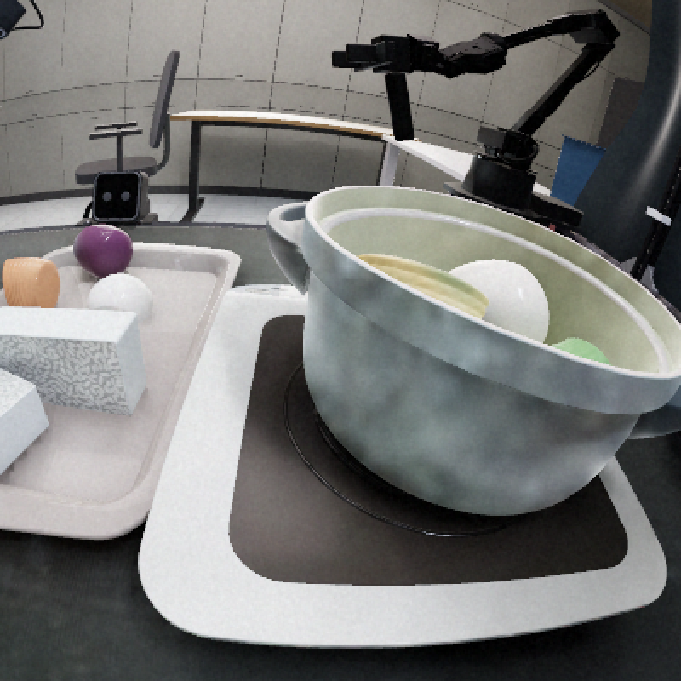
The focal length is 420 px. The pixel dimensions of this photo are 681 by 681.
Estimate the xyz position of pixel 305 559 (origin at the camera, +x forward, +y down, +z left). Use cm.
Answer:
(8.5, 4.9, 0.8)

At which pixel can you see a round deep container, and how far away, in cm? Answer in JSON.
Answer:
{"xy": [479, 438], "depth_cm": 8.0}

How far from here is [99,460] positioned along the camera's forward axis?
0.13m

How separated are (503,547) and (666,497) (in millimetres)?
147

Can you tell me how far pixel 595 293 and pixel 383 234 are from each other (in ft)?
0.27

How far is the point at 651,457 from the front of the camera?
189mm

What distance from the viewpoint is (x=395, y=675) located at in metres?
0.09

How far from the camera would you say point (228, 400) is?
0.410 ft

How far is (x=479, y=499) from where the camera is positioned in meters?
0.09

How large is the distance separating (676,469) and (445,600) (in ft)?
0.66

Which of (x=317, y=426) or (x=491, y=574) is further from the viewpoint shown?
(x=317, y=426)

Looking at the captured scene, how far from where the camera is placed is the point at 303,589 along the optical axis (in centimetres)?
7.9

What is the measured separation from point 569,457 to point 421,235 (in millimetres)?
108

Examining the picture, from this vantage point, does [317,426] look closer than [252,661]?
No

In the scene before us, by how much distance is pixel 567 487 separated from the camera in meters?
0.09

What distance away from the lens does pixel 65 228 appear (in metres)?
0.33

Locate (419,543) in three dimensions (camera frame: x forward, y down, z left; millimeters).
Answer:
(93, 49, -20)
